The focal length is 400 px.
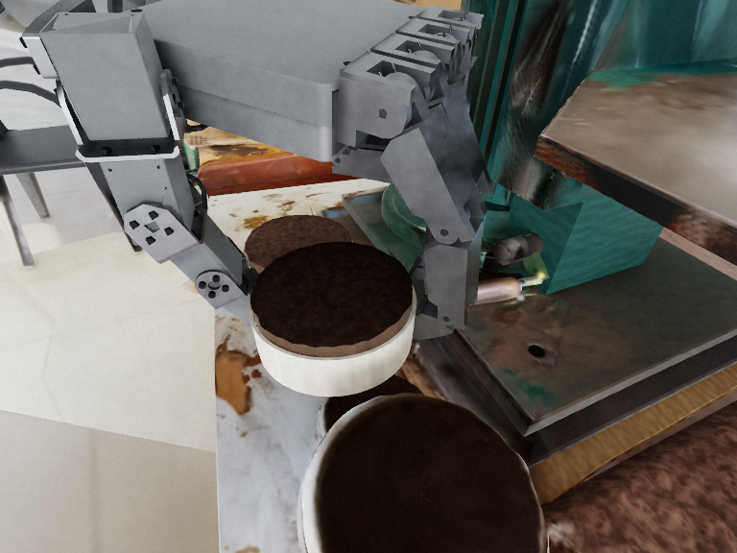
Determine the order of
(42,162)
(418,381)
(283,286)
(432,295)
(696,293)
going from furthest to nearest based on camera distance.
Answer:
(42,162), (696,293), (418,381), (283,286), (432,295)

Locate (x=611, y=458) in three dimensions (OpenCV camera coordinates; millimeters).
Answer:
(191, 142, 317)

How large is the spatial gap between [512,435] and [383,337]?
7.14 inches

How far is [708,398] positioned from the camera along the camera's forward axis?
0.36m

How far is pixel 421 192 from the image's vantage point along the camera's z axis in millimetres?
169

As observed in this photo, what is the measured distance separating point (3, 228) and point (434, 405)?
80.83 inches

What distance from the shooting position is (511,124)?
33.3cm

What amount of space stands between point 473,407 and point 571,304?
15.7 centimetres

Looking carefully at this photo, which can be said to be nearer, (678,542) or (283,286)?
(283,286)

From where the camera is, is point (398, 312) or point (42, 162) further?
point (42, 162)

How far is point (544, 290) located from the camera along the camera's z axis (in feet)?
1.36

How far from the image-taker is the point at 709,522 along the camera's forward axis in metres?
0.27

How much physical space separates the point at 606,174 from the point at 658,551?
0.839 ft

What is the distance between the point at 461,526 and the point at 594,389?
23.7 cm

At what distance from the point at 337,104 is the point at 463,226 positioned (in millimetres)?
71

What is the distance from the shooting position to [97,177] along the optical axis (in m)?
1.59

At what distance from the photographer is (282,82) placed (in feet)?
0.51

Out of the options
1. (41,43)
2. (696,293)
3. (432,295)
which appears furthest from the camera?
(696,293)

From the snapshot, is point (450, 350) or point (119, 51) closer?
point (119, 51)

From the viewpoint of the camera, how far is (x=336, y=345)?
19.5cm

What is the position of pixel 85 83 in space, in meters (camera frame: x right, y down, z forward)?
(-0.104, -0.071, 0.149)

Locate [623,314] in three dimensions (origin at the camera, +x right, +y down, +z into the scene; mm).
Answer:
(250, 37, 396)

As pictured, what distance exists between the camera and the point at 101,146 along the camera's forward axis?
0.17m
